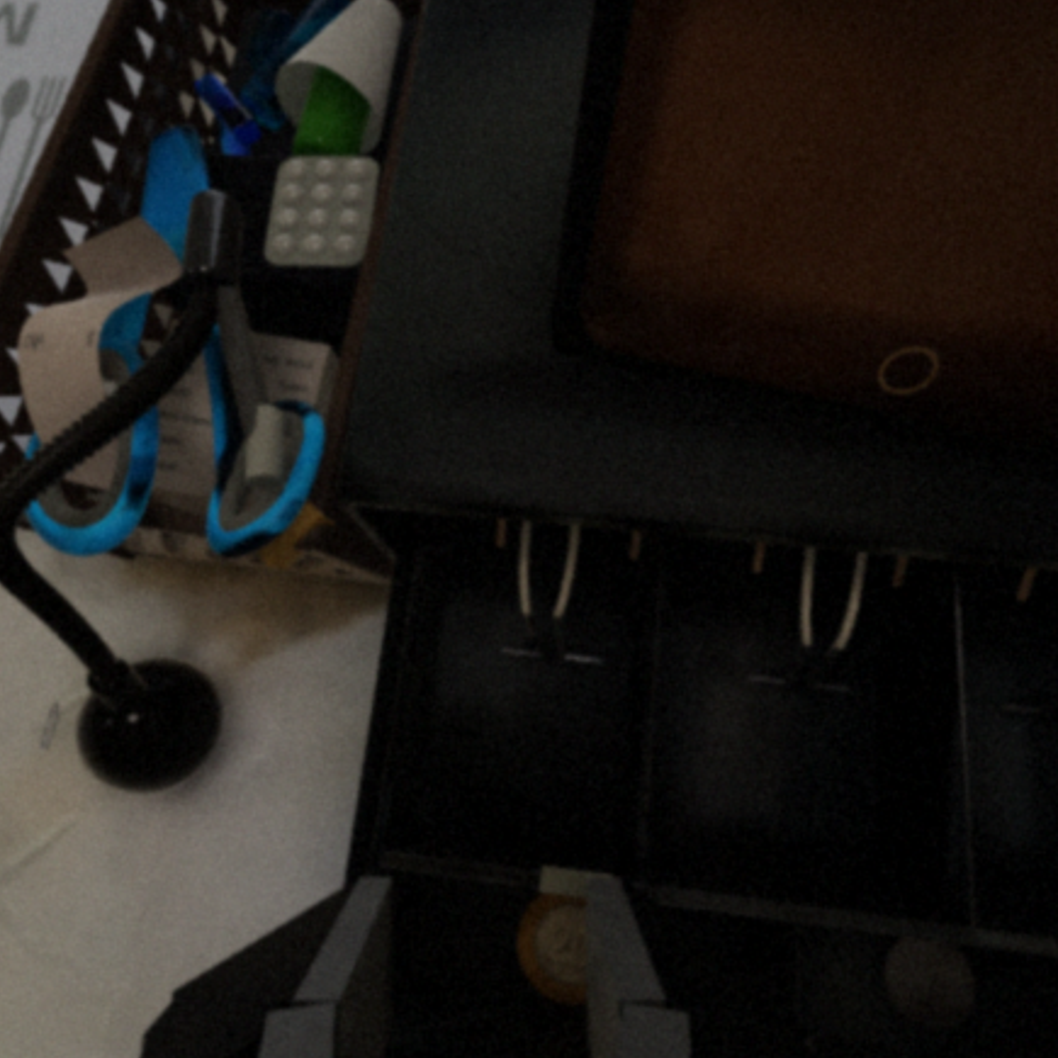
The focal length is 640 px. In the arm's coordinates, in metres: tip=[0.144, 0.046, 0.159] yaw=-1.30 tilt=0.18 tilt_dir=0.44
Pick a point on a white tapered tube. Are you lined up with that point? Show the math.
White tapered tube: at (366, 30)
Going straight down, the gripper lands at: (505, 865)
Gap right in the image ≈ -0.050 m
Gap up in the image ≈ 0.282 m
Image right, in the arm's axes = (cos(yaw), sin(yaw)) = (cos(-1.30), sin(-1.30)) = (0.267, -0.964)
Image up, in the arm's axes = (-sin(yaw), cos(yaw)) = (0.964, 0.267)
Move = gap right * image right + gap up * image up = -0.050 * (0.267, -0.964) + 0.282 * (0.964, 0.267) = (0.258, 0.123) m
New position = tip + move = (0.144, 0.046) + (0.258, 0.123) = (0.402, 0.169) m
Distance to move = sqrt(0.258^2 + 0.123^2) = 0.286 m
Lined up (within 0.02 m)? 0.286 >= 0.02, so no
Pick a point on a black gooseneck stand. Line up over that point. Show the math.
Black gooseneck stand: at (164, 726)
Going straight down, the gripper lands at: (505, 865)
Gap right in the image ≈ -0.110 m
Gap up in the image ≈ 0.039 m
Image right, in the arm's axes = (cos(yaw), sin(yaw)) = (cos(-1.30), sin(-1.30)) = (0.267, -0.964)
Image up, in the arm's axes = (-sin(yaw), cos(yaw)) = (0.964, 0.267)
Move = gap right * image right + gap up * image up = -0.110 * (0.267, -0.964) + 0.039 * (0.964, 0.267) = (0.008, 0.116) m
New position = tip + move = (0.144, 0.046) + (0.008, 0.116) = (0.152, 0.162) m
Distance to move = sqrt(0.008^2 + 0.116^2) = 0.116 m
Lined up to begin with (within 0.02 m)? 0.116 >= 0.02, so no
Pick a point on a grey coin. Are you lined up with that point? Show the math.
Grey coin: at (920, 983)
Going straight down, the gripper lands at: (505, 865)
Gap right in the image ≈ 0.110 m
Gap up in the image ≈ -0.029 m
Image right, in the arm's axes = (cos(yaw), sin(yaw)) = (cos(-1.30), sin(-1.30)) = (0.267, -0.964)
Image up, in the arm's axes = (-sin(yaw), cos(yaw)) = (0.964, 0.267)
Move = gap right * image right + gap up * image up = 0.110 * (0.267, -0.964) + (-0.029) * (0.964, 0.267) = (0.001, -0.114) m
New position = tip + move = (0.144, 0.046) + (0.001, -0.114) = (0.145, -0.068) m
Distance to move = sqrt(0.001^2 + (-0.114)^2) = 0.114 m
Lined up (within 0.02 m)? 0.114 >= 0.02, so no
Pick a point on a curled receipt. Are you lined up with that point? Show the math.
Curled receipt: at (74, 383)
Going straight down, the gripper lands at: (505, 865)
Gap right in the image ≈ -0.113 m
Gap up in the image ≈ 0.128 m
Image right, in the arm's axes = (cos(yaw), sin(yaw)) = (cos(-1.30), sin(-1.30)) = (0.267, -0.964)
Image up, in the arm's axes = (-sin(yaw), cos(yaw)) = (0.964, 0.267)
Move = gap right * image right + gap up * image up = -0.113 * (0.267, -0.964) + 0.128 * (0.964, 0.267) = (0.093, 0.143) m
New position = tip + move = (0.144, 0.046) + (0.093, 0.143) = (0.237, 0.189) m
Distance to move = sqrt(0.093^2 + 0.143^2) = 0.171 m
Lined up (within 0.02 m)? 0.171 >= 0.02, so no
